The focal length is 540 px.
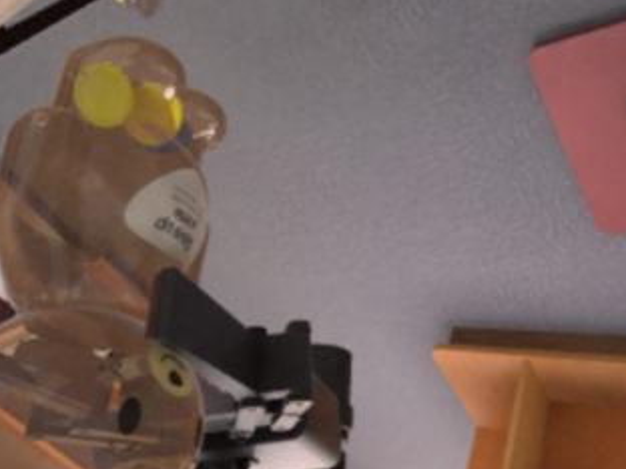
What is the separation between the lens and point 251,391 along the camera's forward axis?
0.231 meters

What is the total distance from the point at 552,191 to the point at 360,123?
0.458 meters

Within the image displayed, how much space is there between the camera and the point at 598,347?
1369mm

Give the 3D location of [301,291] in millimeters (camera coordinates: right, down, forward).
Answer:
(-28, 185, 1924)

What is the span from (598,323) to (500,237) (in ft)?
1.187

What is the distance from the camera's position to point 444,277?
1.512 metres

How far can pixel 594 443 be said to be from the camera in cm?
139.2

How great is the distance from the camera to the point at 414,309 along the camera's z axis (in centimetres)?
169.7

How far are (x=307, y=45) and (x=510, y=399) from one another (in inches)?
46.67

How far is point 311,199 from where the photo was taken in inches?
59.87

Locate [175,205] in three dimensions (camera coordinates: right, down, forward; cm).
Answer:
(-4.7, -1.2, 19.6)

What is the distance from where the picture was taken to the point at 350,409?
0.504 m

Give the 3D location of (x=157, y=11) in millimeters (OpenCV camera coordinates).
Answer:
(-367, -536, 1255)

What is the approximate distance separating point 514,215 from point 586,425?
631mm

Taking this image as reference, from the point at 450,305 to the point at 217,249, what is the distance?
2.763ft

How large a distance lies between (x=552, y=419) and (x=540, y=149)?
2.698ft

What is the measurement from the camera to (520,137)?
3.462ft

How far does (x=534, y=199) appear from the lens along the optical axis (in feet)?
3.804
